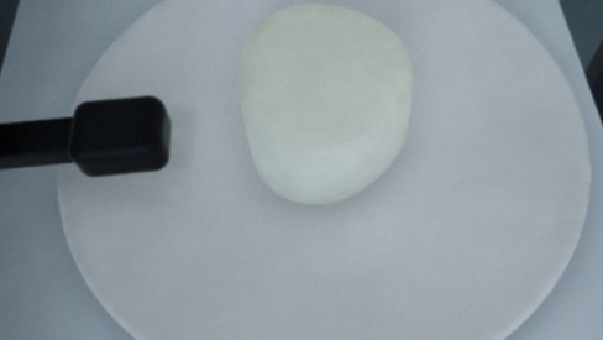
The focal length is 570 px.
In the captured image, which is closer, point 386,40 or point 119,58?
point 386,40

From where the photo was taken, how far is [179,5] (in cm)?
20.3

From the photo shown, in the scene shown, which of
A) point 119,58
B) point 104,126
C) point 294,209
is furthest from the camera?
point 119,58

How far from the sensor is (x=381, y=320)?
14.4 centimetres

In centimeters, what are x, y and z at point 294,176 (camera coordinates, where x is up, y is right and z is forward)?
(-0.2, -0.2, 15.5)

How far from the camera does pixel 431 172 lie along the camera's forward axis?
172 millimetres

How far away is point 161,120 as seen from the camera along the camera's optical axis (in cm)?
15.2

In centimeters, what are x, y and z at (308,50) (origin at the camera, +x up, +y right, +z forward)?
(3.4, 0.2, 16.1)

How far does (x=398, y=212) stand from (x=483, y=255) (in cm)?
2.7

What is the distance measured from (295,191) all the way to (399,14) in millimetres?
83

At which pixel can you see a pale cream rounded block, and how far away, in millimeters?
(315, 137), 146 millimeters

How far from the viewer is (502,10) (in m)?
0.191

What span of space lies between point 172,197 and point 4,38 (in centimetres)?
6.5

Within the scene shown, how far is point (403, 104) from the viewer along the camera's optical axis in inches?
6.05

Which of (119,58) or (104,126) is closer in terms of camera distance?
(104,126)

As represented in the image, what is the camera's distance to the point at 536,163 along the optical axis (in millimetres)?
163

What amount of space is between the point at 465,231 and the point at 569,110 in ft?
0.169

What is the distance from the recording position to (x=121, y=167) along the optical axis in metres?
0.151
